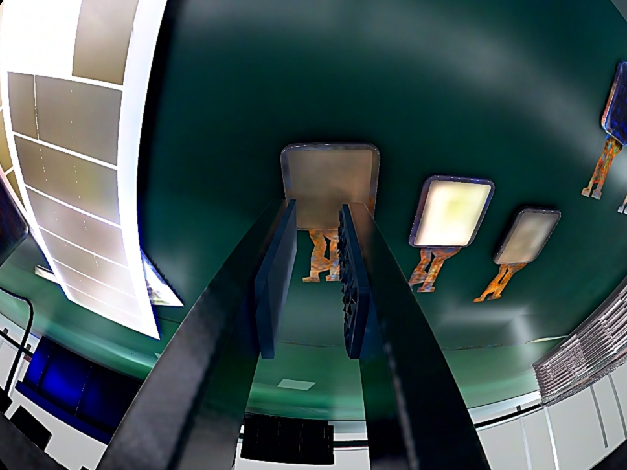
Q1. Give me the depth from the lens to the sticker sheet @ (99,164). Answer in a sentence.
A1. The distance from the camera to the sticker sheet @ (99,164) is 0.087 metres.

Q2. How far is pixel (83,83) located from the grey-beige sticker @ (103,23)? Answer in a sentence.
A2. The 3D distance between pixel (83,83) and the grey-beige sticker @ (103,23) comes to 0.025 metres.

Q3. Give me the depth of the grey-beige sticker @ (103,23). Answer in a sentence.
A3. From where the picture was taken, the grey-beige sticker @ (103,23) is about 0.050 metres away.

